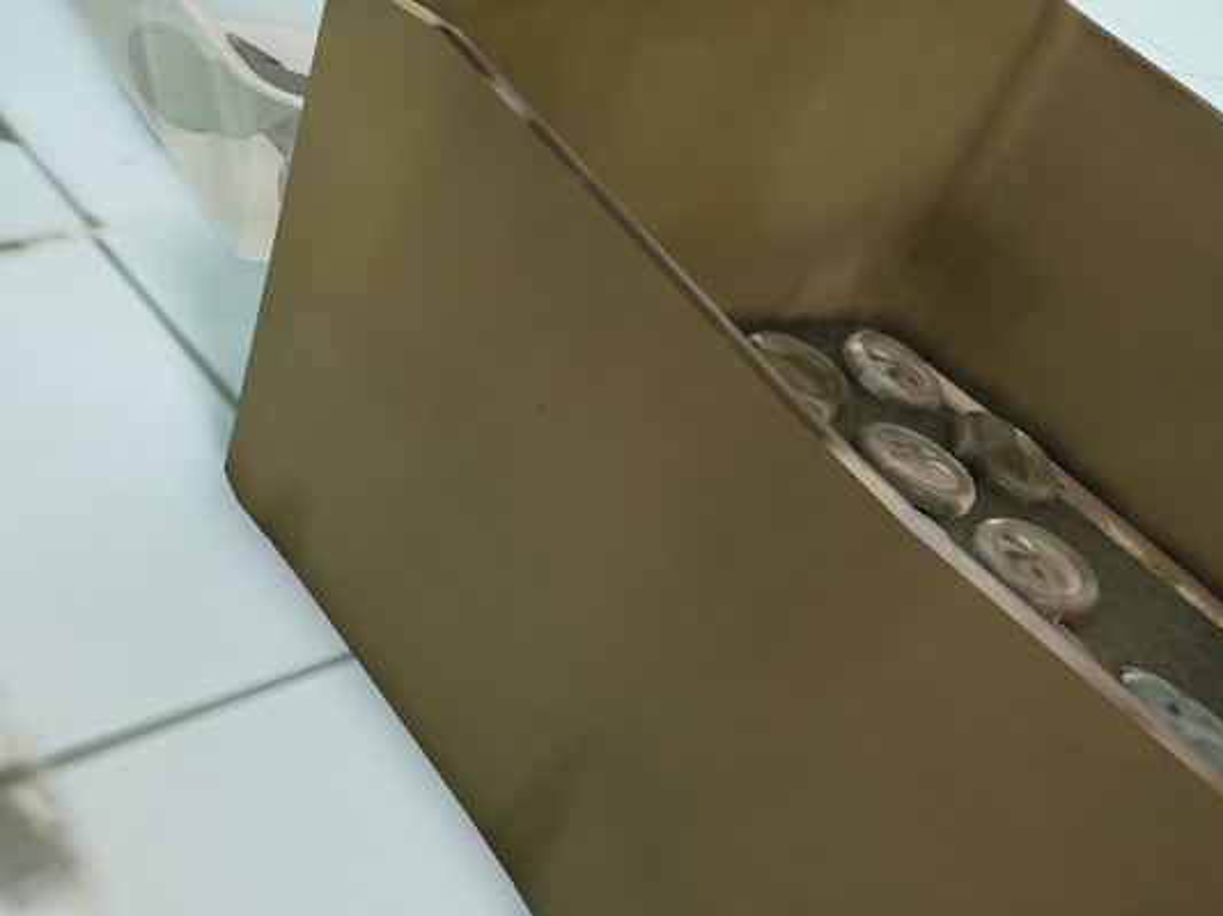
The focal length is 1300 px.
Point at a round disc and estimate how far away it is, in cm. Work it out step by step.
Location: (990, 455)
Edge pixels: (959, 415), (1048, 504)
Span in the image = √((1048 - 959)² + (504 - 415)²) = 126 px
Actual span ≈ 4.2 cm
Distance = focal length · actual span / span in the image = 1300 · 4.2 / 126 = 43.3 cm
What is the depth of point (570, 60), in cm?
29.2
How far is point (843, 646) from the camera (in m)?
0.18
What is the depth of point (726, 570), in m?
0.19
